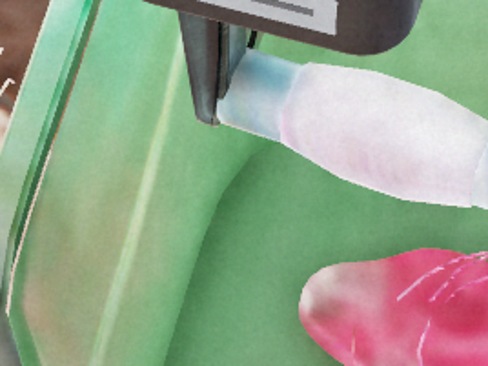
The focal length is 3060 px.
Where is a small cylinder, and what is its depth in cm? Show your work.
Pixel: (303, 106)
Edges: (372, 189), (408, 82)
Apparent size = √((408 − 372)² + (189 − 82)²) = 113 px
Physical size ≈ 1.9 cm
Depth = focal length × physical size / apparent size = 3060 × 1.9 / 113 = 51.5 cm
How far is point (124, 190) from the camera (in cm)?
65.5
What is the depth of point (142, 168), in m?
0.667
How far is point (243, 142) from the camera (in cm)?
74.5
